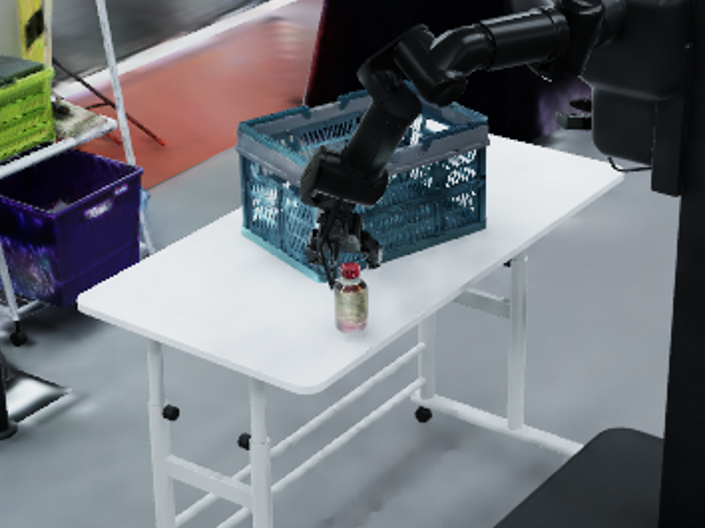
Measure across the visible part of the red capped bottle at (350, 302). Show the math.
True size ≈ 10.8 cm
Edge pixels: (350, 278), (350, 334)
Size in the image = 334 - 278 = 56 px
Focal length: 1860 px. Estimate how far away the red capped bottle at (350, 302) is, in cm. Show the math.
Distance from the camera = focal length × true size / size in the image = 1860 × 10.8 / 56 = 358.7 cm
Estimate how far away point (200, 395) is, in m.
4.828
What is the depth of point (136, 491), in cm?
441.8
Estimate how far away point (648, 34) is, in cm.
324.7
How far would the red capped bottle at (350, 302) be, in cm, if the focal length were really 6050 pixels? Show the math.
Distance from the camera = focal length × true size / size in the image = 6050 × 10.8 / 56 = 1166.8 cm
